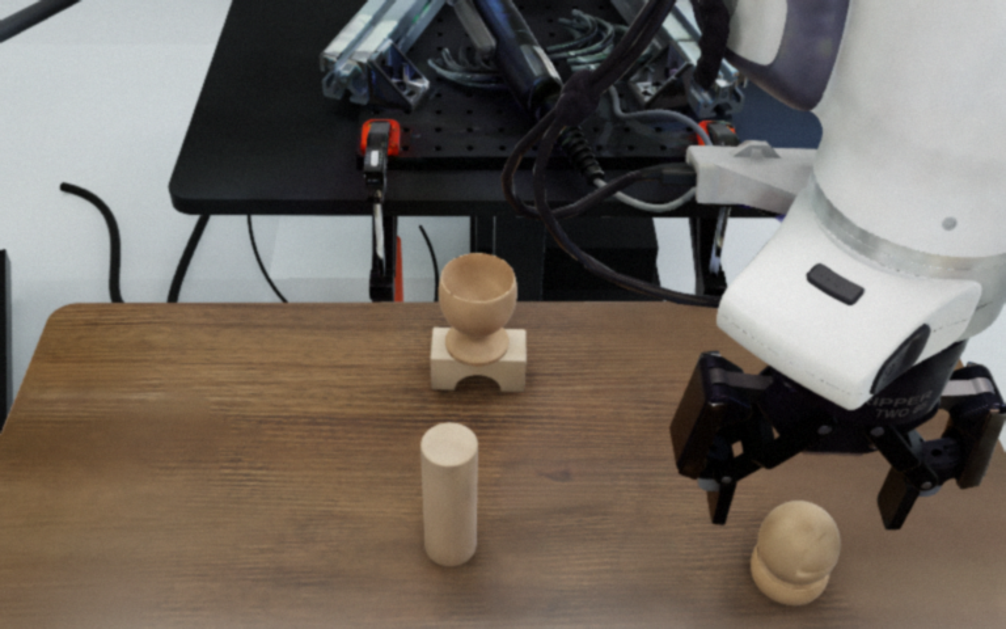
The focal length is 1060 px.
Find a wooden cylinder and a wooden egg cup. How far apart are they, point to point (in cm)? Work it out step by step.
Wooden cylinder: pixel (442, 501), depth ≈ 55.4 cm
Wooden egg cup: pixel (480, 340), depth ≈ 67.0 cm
Difference across the image ≈ 8.3 cm
Depth difference = 67.0 − 55.4 = 11.6 cm
Distance = √(difference across the image² + depth difference²) = √(8.3² + 11.6²) = 14.3 cm
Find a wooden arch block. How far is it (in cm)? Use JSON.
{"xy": [442, 371], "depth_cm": 68.1}
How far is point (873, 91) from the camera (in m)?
0.36
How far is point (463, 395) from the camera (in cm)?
69.1
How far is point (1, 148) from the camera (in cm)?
207.9
